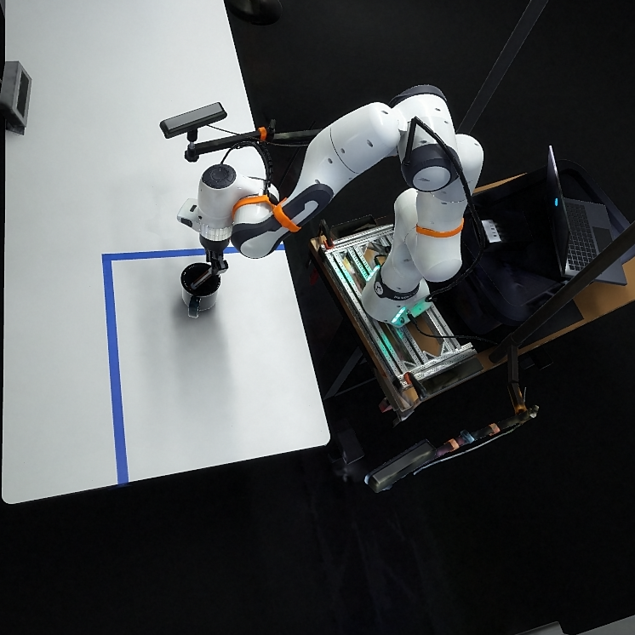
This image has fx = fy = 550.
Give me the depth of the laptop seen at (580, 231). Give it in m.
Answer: 1.72m
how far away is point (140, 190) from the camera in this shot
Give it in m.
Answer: 1.67m
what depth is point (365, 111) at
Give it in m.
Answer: 1.01m
